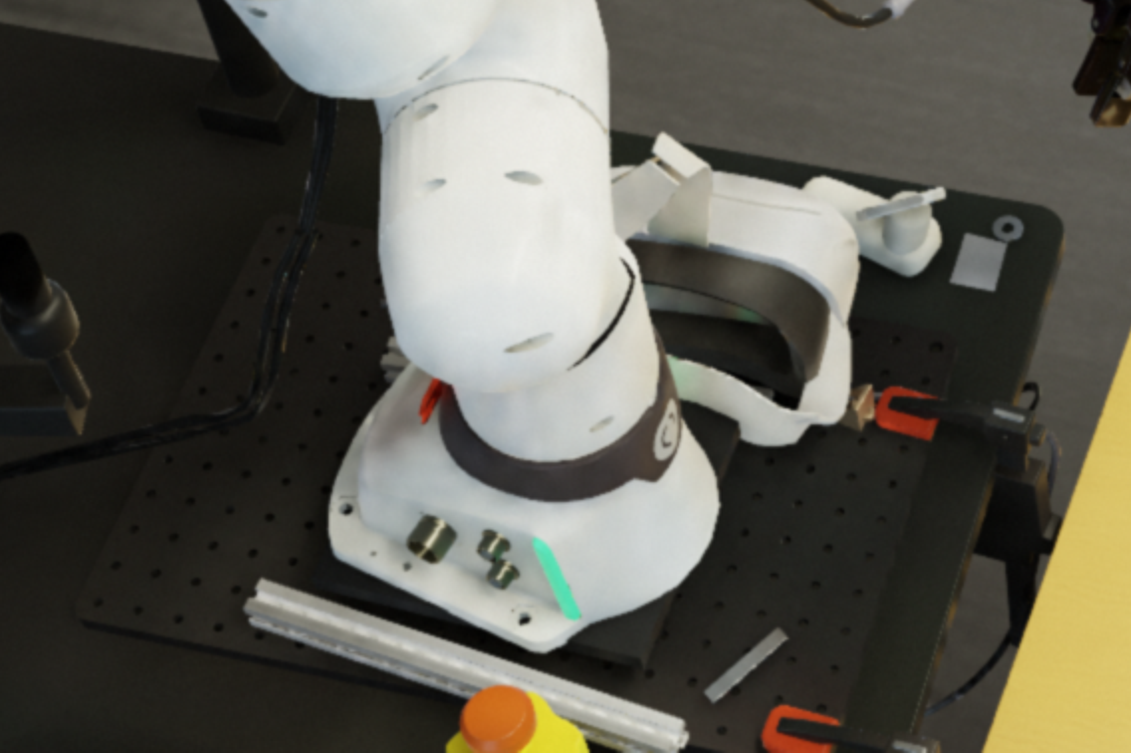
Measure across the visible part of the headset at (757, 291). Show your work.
Physical size: about 17.3 cm
Edge pixels: (708, 163), (809, 424)
Size in the image = sqrt((809 - 708)^2 + (424 - 163)^2) = 280 px
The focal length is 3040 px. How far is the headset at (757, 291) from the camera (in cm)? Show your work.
Depth = focal length * physical size / size in the image = 3040 * 17.3 / 280 = 187.8 cm
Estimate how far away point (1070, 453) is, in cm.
303.3
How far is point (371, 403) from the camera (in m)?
1.848
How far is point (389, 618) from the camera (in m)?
1.753
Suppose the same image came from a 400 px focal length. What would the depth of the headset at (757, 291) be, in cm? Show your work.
Depth = focal length * physical size / size in the image = 400 * 17.3 / 280 = 24.7 cm
